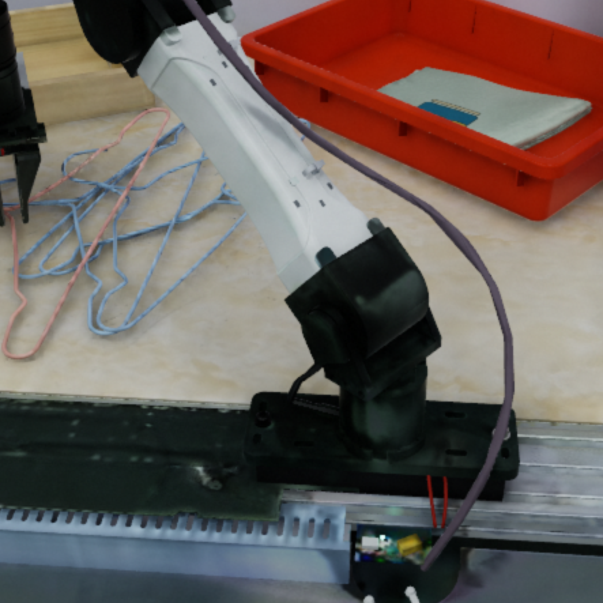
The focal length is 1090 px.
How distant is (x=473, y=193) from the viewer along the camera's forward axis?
3.659 feet

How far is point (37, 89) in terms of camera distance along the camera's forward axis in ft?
4.029

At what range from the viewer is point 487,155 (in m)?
1.054

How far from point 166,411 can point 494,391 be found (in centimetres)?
26.4

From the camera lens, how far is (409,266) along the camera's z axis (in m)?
0.749

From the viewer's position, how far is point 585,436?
0.842m

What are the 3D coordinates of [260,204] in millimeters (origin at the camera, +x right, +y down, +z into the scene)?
(-28, -67, 749)

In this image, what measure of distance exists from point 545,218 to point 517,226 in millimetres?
28

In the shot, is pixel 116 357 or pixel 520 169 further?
pixel 520 169

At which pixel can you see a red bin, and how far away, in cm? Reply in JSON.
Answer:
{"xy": [355, 44], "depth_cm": 139.2}

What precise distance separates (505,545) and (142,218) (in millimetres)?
491

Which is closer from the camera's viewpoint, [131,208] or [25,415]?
[25,415]

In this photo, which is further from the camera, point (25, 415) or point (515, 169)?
point (515, 169)

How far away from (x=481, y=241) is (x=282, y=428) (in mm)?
345

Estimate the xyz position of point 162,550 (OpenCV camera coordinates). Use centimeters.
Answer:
(-9.8, 17.7, 78.0)

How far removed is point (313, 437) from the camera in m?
0.802

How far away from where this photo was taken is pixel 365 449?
778mm

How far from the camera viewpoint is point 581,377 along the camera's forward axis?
89.4 centimetres
